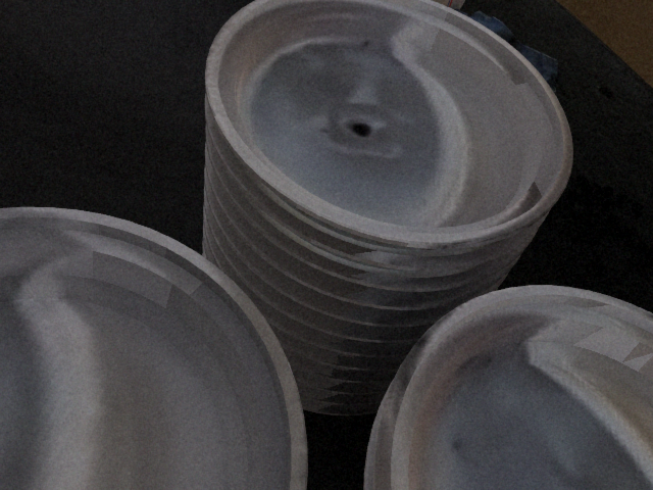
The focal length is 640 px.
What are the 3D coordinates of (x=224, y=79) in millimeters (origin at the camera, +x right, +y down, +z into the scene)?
(-44, -72, 278)

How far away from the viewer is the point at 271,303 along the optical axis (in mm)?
297

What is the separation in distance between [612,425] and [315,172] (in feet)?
0.524

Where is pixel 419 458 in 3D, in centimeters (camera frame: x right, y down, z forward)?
(3.3, 7.6, 22.9)

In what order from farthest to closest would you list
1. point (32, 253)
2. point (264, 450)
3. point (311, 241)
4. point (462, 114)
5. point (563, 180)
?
1. point (462, 114)
2. point (563, 180)
3. point (311, 241)
4. point (32, 253)
5. point (264, 450)

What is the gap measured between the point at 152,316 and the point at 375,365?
0.131 metres

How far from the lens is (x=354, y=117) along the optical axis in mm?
310

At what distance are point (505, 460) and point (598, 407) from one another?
1.98 inches

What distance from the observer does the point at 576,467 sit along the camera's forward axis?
0.790 feet

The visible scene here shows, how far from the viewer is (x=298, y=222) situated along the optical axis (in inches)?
9.90

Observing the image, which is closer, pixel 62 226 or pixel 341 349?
pixel 62 226

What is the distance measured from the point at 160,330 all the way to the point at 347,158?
0.116 metres

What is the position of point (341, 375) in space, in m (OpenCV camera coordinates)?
(0.008, 0.067, 0.331)

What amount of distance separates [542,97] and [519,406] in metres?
0.152

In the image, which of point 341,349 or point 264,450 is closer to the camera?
point 264,450

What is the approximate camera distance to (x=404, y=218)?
277 millimetres

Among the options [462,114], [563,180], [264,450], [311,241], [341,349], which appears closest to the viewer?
[264,450]

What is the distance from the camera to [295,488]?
0.182 meters

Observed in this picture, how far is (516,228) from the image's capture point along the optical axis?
253mm

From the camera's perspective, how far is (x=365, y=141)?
302 mm

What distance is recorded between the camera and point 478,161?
0.309 metres

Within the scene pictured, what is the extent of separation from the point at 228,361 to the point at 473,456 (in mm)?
97

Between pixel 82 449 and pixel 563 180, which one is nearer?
pixel 82 449
